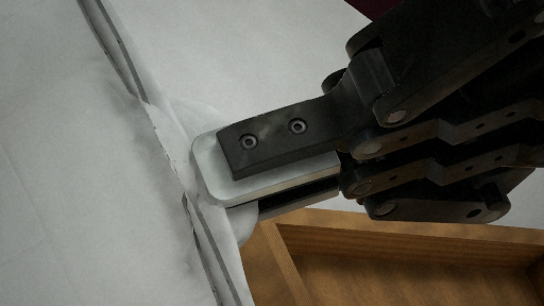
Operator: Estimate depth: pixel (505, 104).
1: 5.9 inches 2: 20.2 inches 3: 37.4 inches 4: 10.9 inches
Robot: 2
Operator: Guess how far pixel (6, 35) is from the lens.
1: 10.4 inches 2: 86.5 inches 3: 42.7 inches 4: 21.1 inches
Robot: 4
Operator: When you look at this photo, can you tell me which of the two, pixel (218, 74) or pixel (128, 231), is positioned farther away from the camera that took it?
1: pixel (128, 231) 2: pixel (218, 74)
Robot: 2
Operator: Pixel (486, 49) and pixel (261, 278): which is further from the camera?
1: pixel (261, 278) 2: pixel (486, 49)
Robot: 1
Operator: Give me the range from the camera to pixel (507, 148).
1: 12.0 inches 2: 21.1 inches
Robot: 2
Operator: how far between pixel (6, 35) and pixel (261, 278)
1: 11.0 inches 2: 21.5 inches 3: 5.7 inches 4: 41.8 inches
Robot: 3
